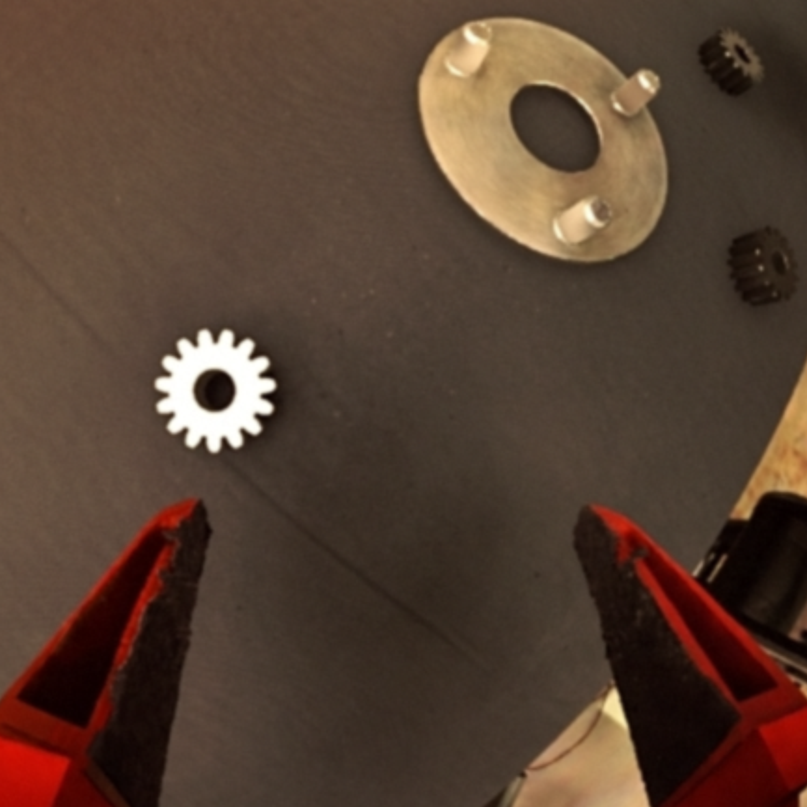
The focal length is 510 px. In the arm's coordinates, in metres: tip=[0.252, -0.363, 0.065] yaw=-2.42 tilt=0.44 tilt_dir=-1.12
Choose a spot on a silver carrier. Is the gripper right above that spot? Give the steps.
Silver carrier: at (634, 176)
Going straight down, the gripper lands at: (347, 470)
Gap right in the image ≈ 0.140 m
Gap up in the image ≈ 0.141 m
Image right, in the arm's axes = (cos(yaw), sin(yaw)) = (cos(-2.42), sin(-2.42)) = (-0.751, -0.661)
Image up, in the arm's axes = (-sin(yaw), cos(yaw)) = (0.661, -0.751)
Move = gap right · image right + gap up · image up = 0.140 · (-0.751, -0.661) + 0.141 · (0.661, -0.751) = (-0.012, -0.198) m
New position = tip + move = (0.252, -0.363) + (-0.012, -0.198) = (0.240, -0.561) m
Distance to move = √((-0.012)² + (-0.198)²) = 0.198 m
Lined up (within 0.02 m)? 0.198 ≥ 0.02, so no
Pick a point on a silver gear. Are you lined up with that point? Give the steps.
Silver gear: at (185, 407)
Going straight down, the gripper lands at: (347, 470)
Gap right in the image ≈ -0.059 m
Gap up in the image ≈ 0.024 m
Image right, in the arm's axes = (cos(yaw), sin(yaw)) = (cos(-2.42), sin(-2.42)) = (-0.751, -0.661)
Image up, in the arm's axes = (-sin(yaw), cos(yaw)) = (0.661, -0.751)
Move = gap right · image right + gap up · image up = -0.059 · (-0.751, -0.661) + 0.024 · (0.661, -0.751) = (0.060, 0.021) m
New position = tip + move = (0.252, -0.363) + (0.060, 0.021) = (0.312, -0.342) m
Distance to move = √(0.060² + 0.021²) = 0.064 m
Lined up (within 0.02 m)? 0.064 ≥ 0.02, so no
